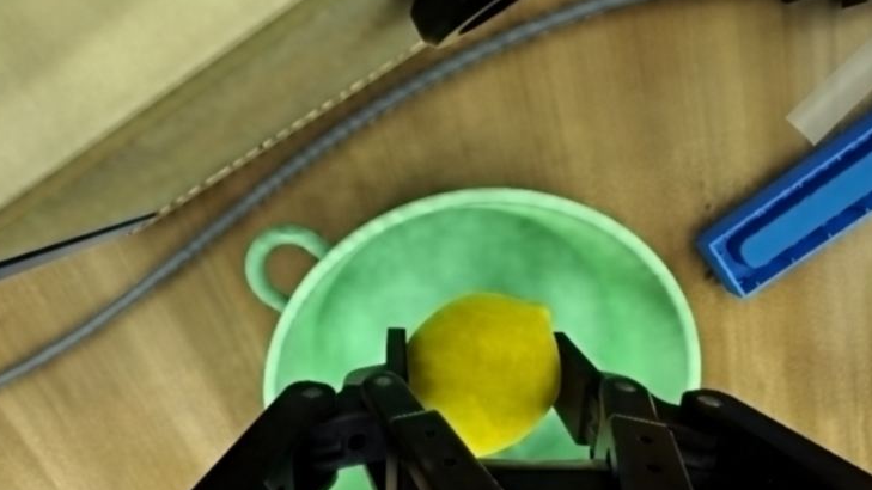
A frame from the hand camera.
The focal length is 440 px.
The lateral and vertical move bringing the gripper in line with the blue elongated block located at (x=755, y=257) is 5 inches right and 1 inch up.
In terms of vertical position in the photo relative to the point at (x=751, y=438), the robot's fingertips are further up.
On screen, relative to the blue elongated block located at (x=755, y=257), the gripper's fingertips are lower.
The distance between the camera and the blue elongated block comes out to 7 inches.
